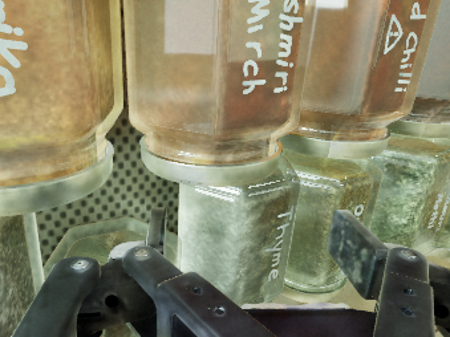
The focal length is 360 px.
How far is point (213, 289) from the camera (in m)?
0.091
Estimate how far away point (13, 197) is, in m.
0.098
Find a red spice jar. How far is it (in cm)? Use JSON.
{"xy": [194, 35], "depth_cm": 11.4}
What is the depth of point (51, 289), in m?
0.096
